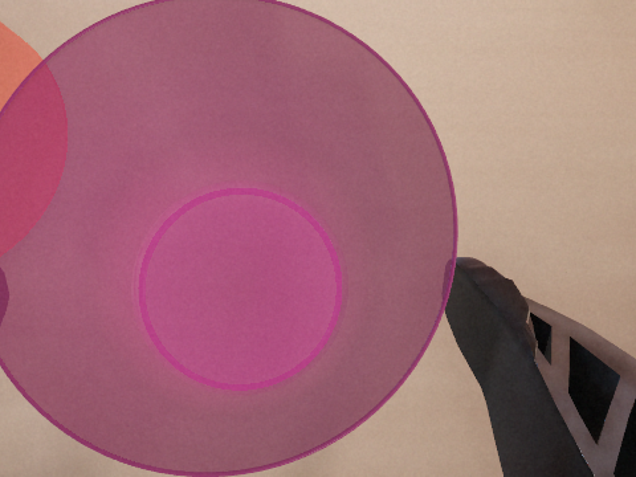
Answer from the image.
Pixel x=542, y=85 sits 215 mm from the camera.
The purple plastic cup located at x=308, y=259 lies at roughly 202 mm from the camera.
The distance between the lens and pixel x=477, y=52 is 216 mm.
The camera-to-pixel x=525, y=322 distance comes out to 116 mm.
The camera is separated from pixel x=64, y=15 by 213 mm.
